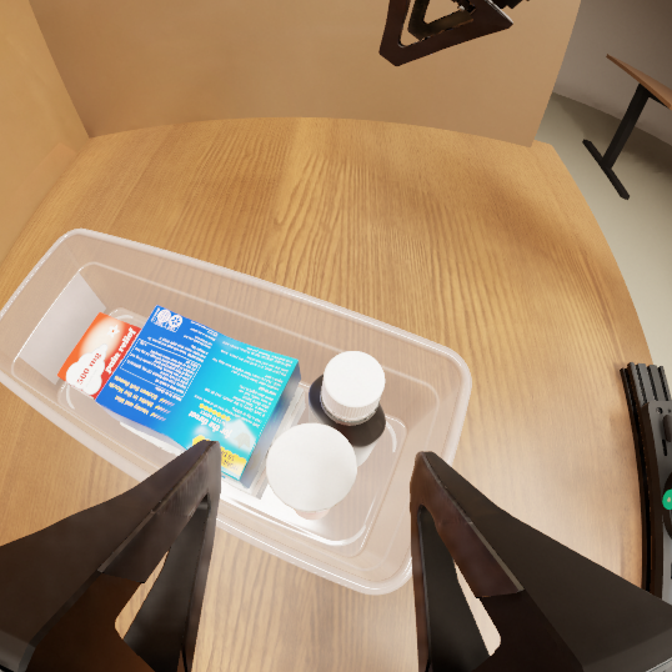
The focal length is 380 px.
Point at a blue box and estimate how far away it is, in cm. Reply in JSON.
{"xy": [247, 401], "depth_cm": 21.3}
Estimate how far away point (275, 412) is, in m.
0.217
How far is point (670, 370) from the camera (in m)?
1.074
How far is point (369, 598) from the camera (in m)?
0.218
